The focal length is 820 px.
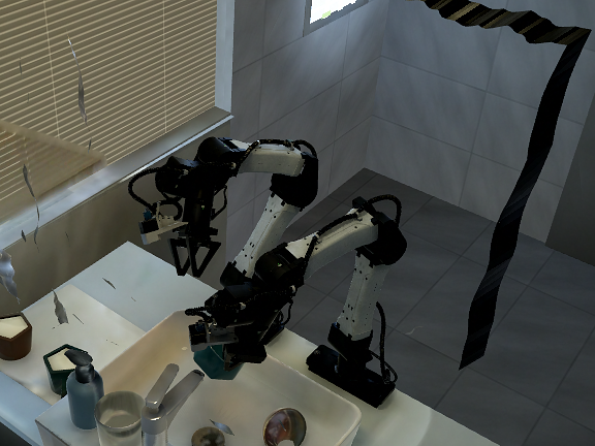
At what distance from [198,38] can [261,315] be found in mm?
1164

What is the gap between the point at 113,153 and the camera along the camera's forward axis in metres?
2.266

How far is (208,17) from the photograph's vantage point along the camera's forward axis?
2.383 metres

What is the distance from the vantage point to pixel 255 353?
60.29 inches

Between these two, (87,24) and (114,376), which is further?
(87,24)

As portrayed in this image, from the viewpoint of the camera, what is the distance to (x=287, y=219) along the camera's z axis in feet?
6.013

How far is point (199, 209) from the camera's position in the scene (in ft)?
5.316

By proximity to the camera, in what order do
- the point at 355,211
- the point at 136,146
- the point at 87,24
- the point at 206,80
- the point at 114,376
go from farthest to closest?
1. the point at 206,80
2. the point at 136,146
3. the point at 87,24
4. the point at 114,376
5. the point at 355,211

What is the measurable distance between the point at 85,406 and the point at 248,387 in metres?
0.394

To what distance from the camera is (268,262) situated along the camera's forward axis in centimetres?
147.2

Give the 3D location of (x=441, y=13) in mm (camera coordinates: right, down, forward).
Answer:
(119, -173, 681)

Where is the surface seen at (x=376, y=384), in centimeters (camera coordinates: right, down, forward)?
(17.2, 35.2, 179.0)

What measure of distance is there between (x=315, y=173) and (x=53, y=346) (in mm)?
717

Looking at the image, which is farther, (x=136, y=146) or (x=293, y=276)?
(x=136, y=146)

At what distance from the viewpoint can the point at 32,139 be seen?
6.529 feet

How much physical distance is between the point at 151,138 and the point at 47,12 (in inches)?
23.09

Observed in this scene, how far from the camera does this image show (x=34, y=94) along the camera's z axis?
1.938m
